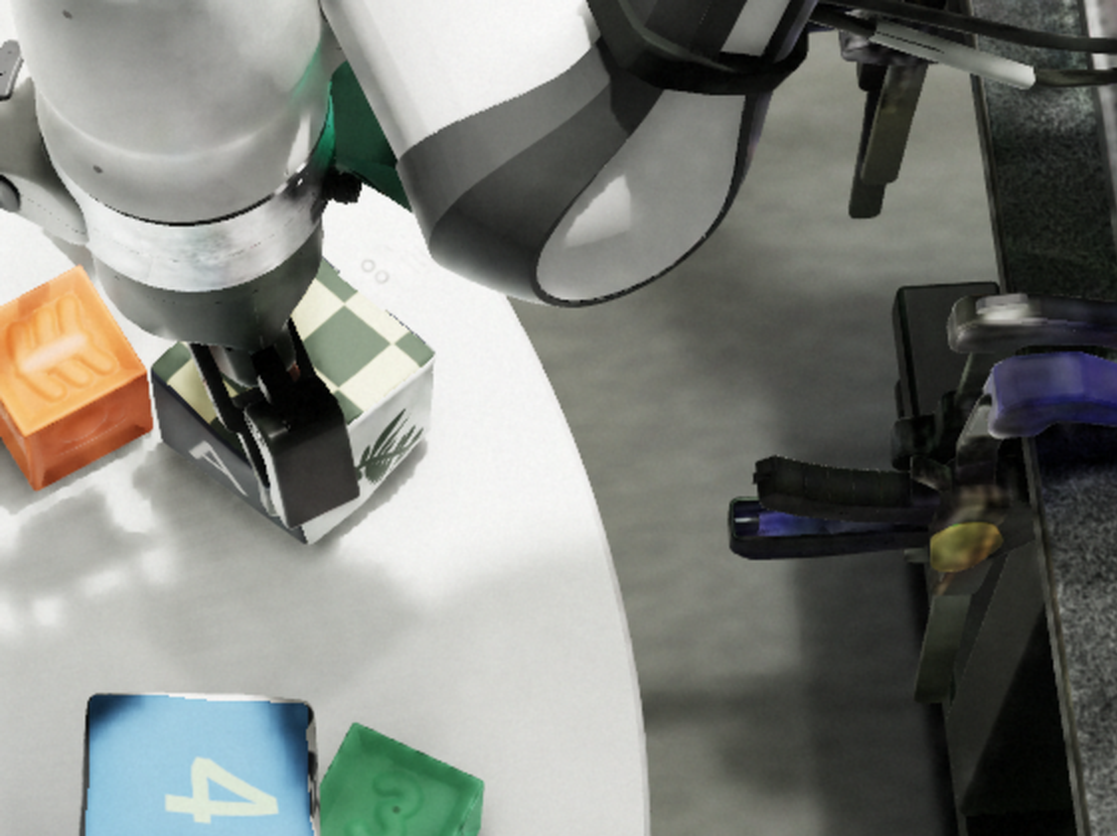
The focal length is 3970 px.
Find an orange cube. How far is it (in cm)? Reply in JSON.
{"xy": [96, 374], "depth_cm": 151.5}
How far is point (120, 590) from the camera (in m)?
1.53
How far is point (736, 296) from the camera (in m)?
2.43
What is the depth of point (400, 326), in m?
1.50
